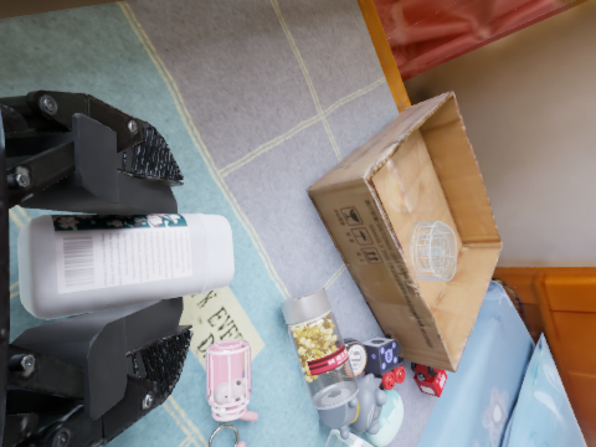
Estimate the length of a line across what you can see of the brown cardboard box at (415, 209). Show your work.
Physical size ≈ 26.5 cm
Edge pixels: (375, 132), (475, 322)
Size in the image = √((475 − 375)² + (322 − 132)²) = 215 px
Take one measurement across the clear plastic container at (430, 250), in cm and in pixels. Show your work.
Physical size ≈ 7.4 cm
Edge pixels: (430, 221), (430, 280)
Size in the image = 280 − 221 = 59 px
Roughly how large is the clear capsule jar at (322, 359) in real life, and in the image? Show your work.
Physical size ≈ 7.0 cm
Edge pixels: (310, 320), (338, 405)
Size in the image = √((338 − 310)² + (405 − 320)²) = 89 px
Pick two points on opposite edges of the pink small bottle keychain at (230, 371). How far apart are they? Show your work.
Physical size ≈ 7.1 cm
Edge pixels: (230, 339), (232, 429)
Size in the image = √((232 − 230)² + (429 − 339)²) = 90 px
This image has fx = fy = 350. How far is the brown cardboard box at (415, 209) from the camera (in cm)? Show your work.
Depth = focal length × physical size / size in the image = 350 × 26.5 / 215 = 43.1 cm
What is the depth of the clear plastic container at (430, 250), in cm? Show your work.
Depth = focal length × physical size / size in the image = 350 × 7.4 / 59 = 43.9 cm
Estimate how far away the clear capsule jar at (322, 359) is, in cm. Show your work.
Depth = focal length × physical size / size in the image = 350 × 7.0 / 89 = 27.5 cm
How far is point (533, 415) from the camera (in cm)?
95.1
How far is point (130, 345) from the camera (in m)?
0.125
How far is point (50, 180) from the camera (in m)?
0.095
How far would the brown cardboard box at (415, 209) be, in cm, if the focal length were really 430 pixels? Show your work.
Depth = focal length × physical size / size in the image = 430 × 26.5 / 215 = 53.0 cm
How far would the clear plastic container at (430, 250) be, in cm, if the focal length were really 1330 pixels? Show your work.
Depth = focal length × physical size / size in the image = 1330 × 7.4 / 59 = 166.8 cm
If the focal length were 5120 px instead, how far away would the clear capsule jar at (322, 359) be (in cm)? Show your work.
Depth = focal length × physical size / size in the image = 5120 × 7.0 / 89 = 402.7 cm
